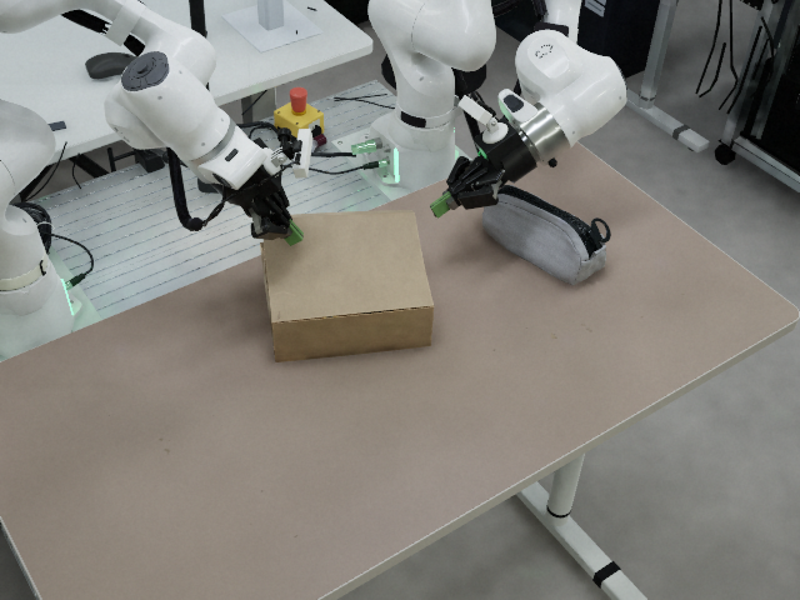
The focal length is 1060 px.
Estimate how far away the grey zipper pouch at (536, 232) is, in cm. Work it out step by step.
True size ≈ 22.2 cm
Endpoints: (482, 212), (605, 259)
Apparent size = sqrt((605 - 482)^2 + (259 - 212)^2) = 132 px
Depth = focal length * true size / apparent size = 1060 * 22.2 / 132 = 178.3 cm
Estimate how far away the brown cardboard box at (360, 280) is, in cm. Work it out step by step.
True size ≈ 24.4 cm
Endpoints: (265, 291), (426, 273)
Apparent size = sqrt((426 - 265)^2 + (291 - 273)^2) = 162 px
Depth = focal length * true size / apparent size = 1060 * 24.4 / 162 = 159.7 cm
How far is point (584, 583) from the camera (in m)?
2.343
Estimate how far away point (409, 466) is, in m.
1.468
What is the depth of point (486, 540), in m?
2.413
